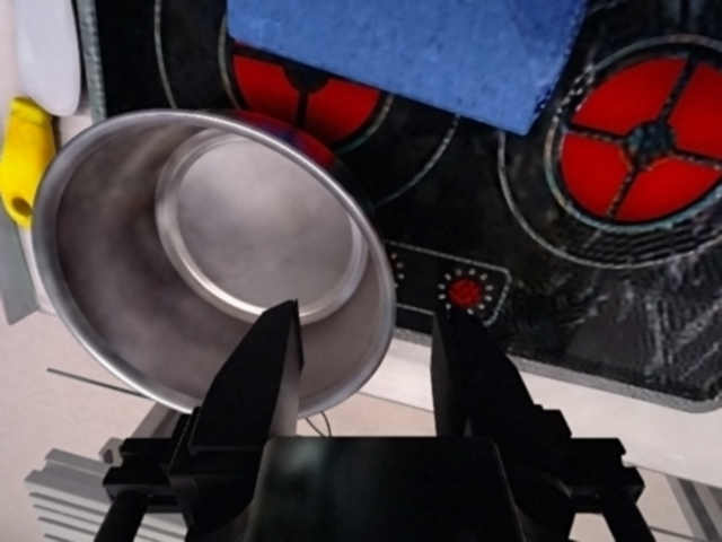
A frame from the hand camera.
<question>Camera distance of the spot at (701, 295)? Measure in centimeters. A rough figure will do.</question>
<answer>Approximately 16 centimeters.</answer>
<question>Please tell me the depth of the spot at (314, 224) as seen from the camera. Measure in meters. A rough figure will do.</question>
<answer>Approximately 0.17 meters.</answer>
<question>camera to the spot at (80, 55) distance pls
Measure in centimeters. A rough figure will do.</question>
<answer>Approximately 16 centimeters.</answer>
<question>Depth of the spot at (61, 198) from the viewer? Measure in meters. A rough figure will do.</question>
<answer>Approximately 0.14 meters.</answer>
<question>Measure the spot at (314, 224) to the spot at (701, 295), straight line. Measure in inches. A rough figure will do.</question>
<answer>Approximately 6 inches.</answer>
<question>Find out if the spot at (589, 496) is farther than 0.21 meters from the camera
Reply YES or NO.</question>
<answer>NO.</answer>
